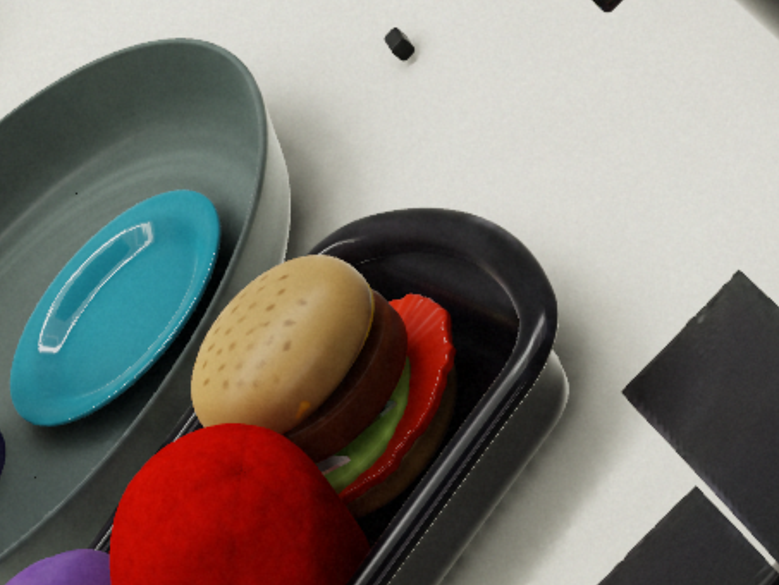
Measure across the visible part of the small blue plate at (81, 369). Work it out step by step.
Actual size ≈ 10.0 cm
Opposite edges: (20, 416), (209, 200)
Apparent size = √((209 − 20)² + (416 − 200)²) = 287 px
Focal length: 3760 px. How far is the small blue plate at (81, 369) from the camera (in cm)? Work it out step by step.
Depth = focal length × actual size / apparent size = 3760 × 10.0 / 287 = 131.0 cm
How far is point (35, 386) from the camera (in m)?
1.316
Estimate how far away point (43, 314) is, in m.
1.343
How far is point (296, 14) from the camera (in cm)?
138.4
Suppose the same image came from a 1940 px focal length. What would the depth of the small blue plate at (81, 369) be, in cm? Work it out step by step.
Depth = focal length × actual size / apparent size = 1940 × 10.0 / 287 = 67.6 cm
